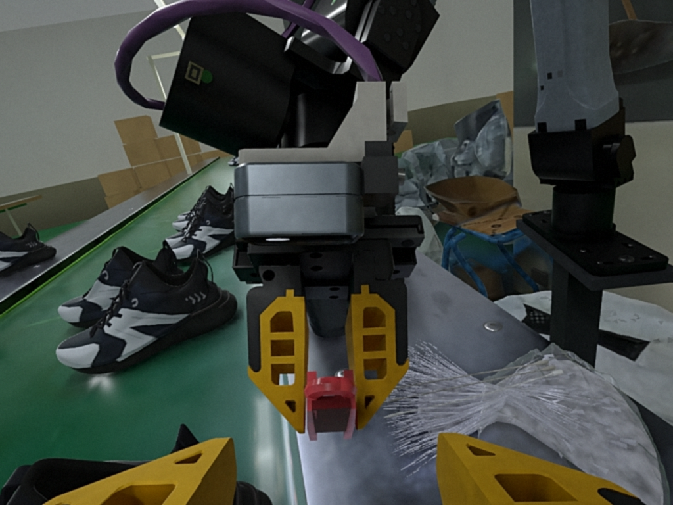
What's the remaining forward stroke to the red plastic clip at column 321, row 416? That'd be 3.6 centimeters.
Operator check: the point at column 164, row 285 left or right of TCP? Left, judging by the image.
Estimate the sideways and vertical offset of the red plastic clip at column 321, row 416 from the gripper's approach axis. Move 0.5 centimeters left and 2.2 centimeters down.
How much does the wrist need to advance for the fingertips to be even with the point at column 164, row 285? Roughly 34.5 centimeters ahead of the tips.
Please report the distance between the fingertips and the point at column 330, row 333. About 27.8 centimeters.
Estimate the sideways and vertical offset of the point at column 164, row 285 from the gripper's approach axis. The gripper should go 21.9 centimeters left and 8.8 centimeters down.
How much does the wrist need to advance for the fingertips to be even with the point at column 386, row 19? Approximately 14.7 centimeters.
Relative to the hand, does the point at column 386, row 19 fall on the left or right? My answer: right.
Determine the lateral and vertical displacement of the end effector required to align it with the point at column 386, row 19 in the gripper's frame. It's 3.0 centimeters right and 14.7 centimeters up.
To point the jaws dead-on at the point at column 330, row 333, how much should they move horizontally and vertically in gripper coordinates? It's 0.3 centimeters left and 11.0 centimeters down.
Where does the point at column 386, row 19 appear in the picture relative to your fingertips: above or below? The point at column 386, row 19 appears above the fingertips in the picture.
